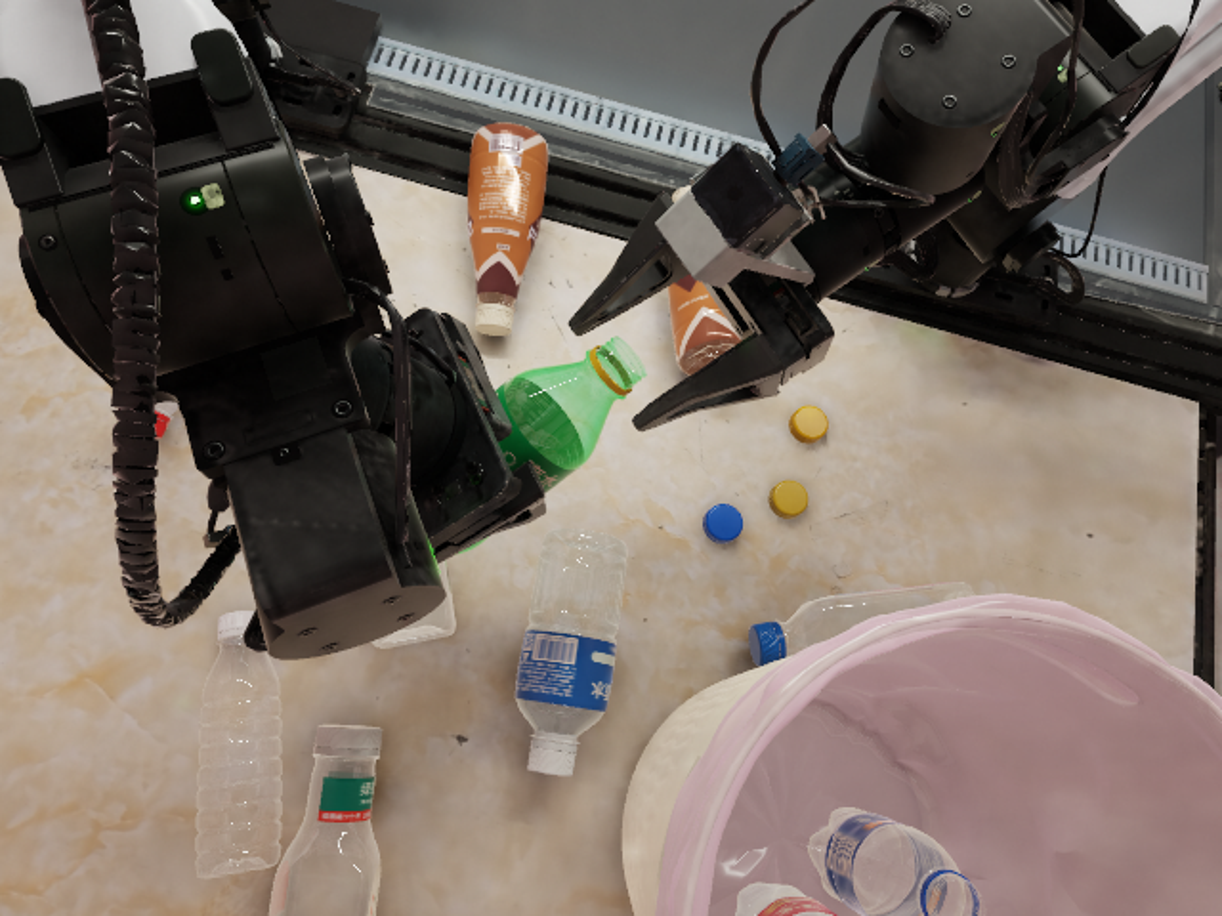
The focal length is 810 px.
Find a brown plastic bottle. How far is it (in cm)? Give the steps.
Position in the image: (508, 168)
Opposite edges: (494, 308), (512, 124)
Size in pixels = √((512 − 494)² + (308 − 124)²) = 185 px
Actual size ≈ 14.3 cm
Distance from the camera = focal length × actual size / size in pixels = 810 × 14.3 / 185 = 62.6 cm
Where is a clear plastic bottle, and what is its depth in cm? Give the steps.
Position in the image: (575, 573)
Opposite edges: (550, 749), (592, 530)
Size in pixels = √((592 − 550)² + (749 − 530)²) = 223 px
Actual size ≈ 14.3 cm
Distance from the camera = focal length × actual size / size in pixels = 810 × 14.3 / 223 = 51.9 cm
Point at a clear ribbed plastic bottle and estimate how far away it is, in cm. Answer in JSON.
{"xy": [251, 781], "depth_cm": 49.3}
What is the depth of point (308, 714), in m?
0.552
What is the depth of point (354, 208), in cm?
22.7
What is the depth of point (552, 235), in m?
0.675
